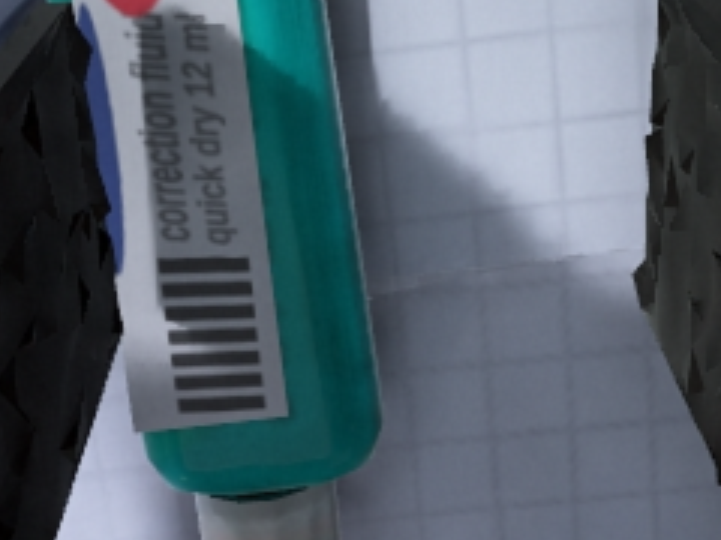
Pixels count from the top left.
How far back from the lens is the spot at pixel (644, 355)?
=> 5.0 inches
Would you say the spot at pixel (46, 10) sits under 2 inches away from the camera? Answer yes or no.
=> no
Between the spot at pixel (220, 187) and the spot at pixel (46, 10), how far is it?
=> 1.1 inches
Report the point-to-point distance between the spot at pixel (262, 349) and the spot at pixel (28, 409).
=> 1.8 inches
